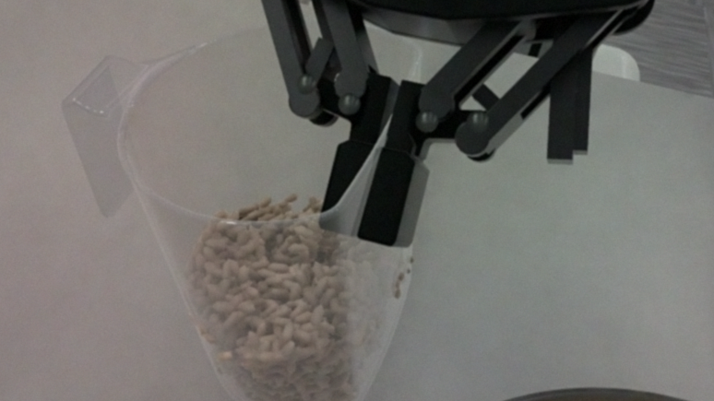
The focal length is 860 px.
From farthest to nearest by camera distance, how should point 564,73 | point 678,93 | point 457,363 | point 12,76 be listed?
1. point 678,93
2. point 12,76
3. point 457,363
4. point 564,73

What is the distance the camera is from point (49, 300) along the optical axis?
0.408 m

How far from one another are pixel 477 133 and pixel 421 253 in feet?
0.926

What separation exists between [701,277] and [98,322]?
1.012 feet

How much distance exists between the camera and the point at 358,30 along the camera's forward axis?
180mm

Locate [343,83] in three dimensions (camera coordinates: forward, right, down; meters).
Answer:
(0.175, -0.003, -0.024)

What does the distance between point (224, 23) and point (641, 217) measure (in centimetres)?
27.4

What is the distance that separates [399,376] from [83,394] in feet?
0.460

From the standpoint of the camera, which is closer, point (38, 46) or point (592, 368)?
point (592, 368)

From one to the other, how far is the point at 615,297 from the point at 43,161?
0.305m

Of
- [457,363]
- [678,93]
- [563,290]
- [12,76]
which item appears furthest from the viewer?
[678,93]

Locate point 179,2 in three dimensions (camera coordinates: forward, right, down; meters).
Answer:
(0.541, -0.111, -0.124)

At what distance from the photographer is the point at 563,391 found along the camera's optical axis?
0.919 feet

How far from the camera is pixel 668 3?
5.925ft

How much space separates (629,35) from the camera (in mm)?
1726

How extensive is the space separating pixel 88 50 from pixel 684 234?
0.356 metres

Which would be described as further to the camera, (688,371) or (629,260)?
(629,260)

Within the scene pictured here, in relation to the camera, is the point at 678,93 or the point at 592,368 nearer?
the point at 592,368

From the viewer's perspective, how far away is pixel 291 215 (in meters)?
0.227

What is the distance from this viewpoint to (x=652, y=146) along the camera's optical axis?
512 mm

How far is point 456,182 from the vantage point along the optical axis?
47.8cm

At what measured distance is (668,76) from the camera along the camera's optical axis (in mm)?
1665

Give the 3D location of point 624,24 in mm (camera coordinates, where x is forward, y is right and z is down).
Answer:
(177, 56, -37)
